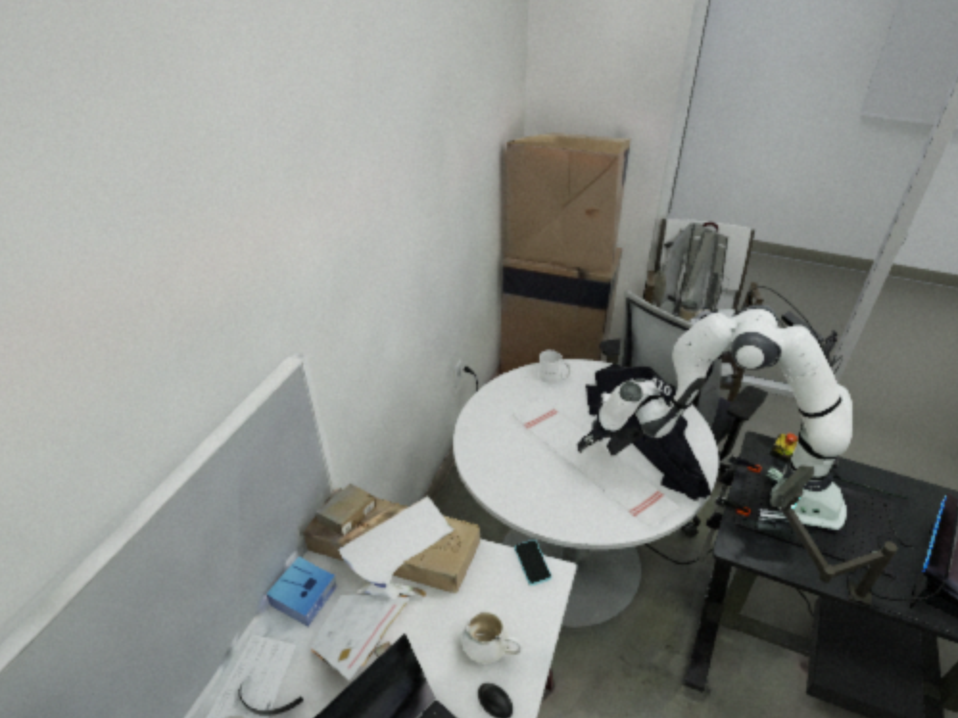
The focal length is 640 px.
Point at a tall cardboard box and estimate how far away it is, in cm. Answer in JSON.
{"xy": [563, 223], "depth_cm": 297.2}
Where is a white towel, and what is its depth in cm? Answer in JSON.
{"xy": [649, 500], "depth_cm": 202.7}
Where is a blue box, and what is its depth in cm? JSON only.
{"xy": [313, 586], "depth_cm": 167.1}
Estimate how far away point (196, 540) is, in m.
1.337
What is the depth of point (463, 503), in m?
2.935
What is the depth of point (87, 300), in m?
1.021
